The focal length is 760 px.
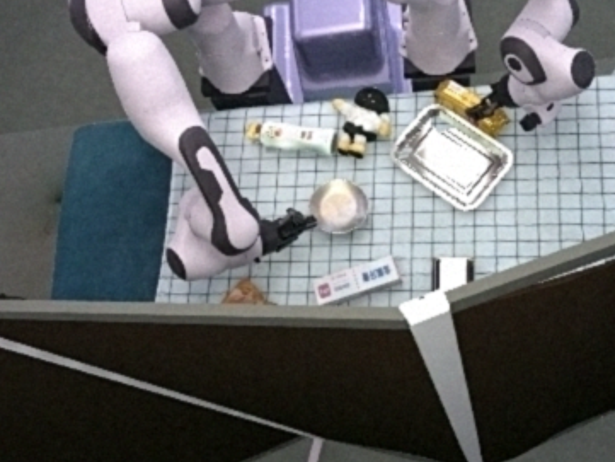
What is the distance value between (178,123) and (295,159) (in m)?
0.540

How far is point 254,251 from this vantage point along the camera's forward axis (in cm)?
152.3

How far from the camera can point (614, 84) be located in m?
1.688

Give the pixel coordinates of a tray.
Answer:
(489, 159)

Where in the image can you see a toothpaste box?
(353,280)

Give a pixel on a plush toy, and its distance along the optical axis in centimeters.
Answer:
(372,116), 172.5 centimeters

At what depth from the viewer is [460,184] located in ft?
5.518

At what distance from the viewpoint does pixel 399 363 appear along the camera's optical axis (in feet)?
2.489

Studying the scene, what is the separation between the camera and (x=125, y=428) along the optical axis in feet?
4.747

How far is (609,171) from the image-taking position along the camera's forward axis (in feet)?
5.310

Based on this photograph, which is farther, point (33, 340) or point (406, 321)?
point (33, 340)

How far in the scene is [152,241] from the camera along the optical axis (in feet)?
5.925

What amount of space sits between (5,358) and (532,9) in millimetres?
1062

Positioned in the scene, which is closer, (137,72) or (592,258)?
(592,258)

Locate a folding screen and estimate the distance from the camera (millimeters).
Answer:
[128, 396], 1245 millimeters

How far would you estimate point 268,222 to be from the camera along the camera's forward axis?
1.566 metres

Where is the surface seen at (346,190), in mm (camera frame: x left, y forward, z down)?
(-90, 1700, -92)

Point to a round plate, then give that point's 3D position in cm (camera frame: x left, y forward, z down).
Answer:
(343,213), at (-8.1, 167.8, -3.8)

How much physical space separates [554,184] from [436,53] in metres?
0.401

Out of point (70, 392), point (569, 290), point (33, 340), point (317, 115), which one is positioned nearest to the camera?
point (569, 290)

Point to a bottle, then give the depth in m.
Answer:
(310, 144), 1.747 m

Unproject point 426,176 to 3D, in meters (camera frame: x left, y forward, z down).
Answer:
(-0.273, 1.707, -0.124)

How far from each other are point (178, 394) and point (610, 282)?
30.69 inches
